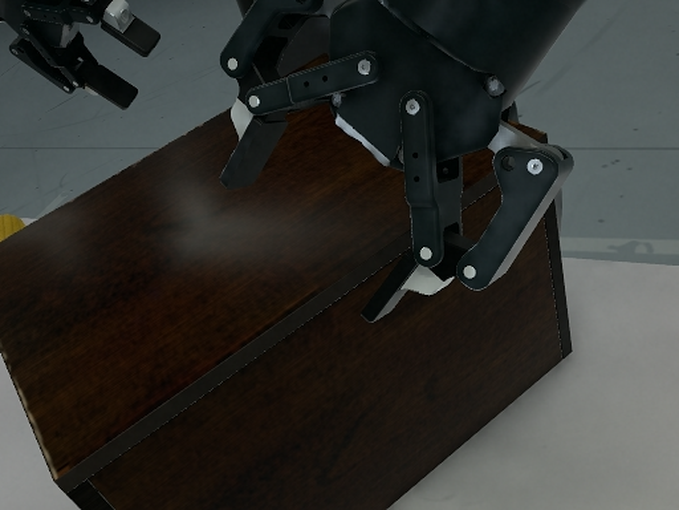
the point at (x=606, y=484) further than 94 centimeters from cam
no
Work out how far the point at (x=423, y=399) is from the camera's viewpoint.
48.2 centimeters
Compute the depth of the point at (x=86, y=11) in camera coordinates.
49.6 centimeters
What's the distance to the point at (x=171, y=256) from the camera position?
45.6 centimeters
Could you check if the point at (x=122, y=262) is closer to the camera than 100 centimeters?
yes
